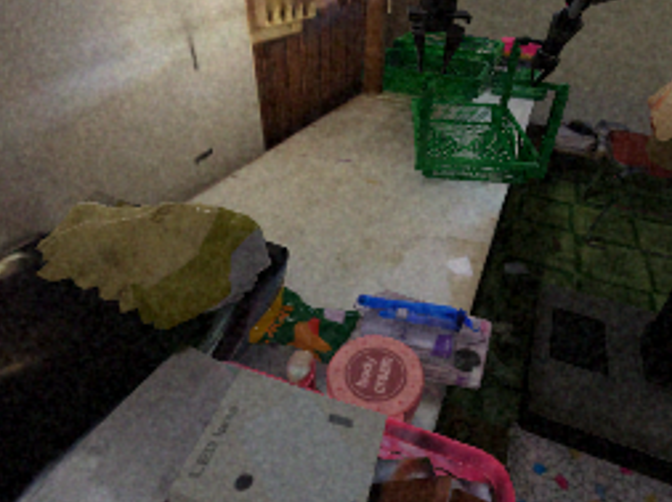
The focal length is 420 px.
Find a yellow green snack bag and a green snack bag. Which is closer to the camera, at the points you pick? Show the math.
Yellow green snack bag: pixel (152, 245), depth ≈ 35.1 cm
Green snack bag: pixel (322, 335), depth ≈ 47.8 cm
Depths: 35.1 < 47.8
Closer: yellow green snack bag
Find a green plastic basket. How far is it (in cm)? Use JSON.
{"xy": [527, 171], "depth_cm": 83.9}
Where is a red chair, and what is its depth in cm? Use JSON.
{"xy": [622, 155], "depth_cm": 171.9}
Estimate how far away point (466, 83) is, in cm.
124.1
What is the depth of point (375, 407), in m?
0.379
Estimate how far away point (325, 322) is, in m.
0.483
